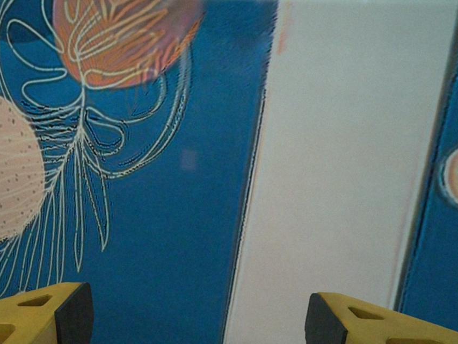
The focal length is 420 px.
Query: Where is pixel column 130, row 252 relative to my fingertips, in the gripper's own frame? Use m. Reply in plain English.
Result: Move 0.069 m left, 0.179 m down and 0.242 m forward.
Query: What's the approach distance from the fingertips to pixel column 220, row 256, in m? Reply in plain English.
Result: 0.213 m from the fingertips.
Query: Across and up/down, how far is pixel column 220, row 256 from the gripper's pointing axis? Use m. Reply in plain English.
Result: The in-plane displacement from the gripper axis to pixel column 220, row 256 amounts to 0.016 m right and 0.158 m down.
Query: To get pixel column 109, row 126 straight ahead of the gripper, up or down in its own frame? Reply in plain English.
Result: To aim directly at pixel column 109, row 126, the end effector must shift, in its own frame, down.
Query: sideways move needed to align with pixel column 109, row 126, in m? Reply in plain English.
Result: 0.092 m left, more or less.
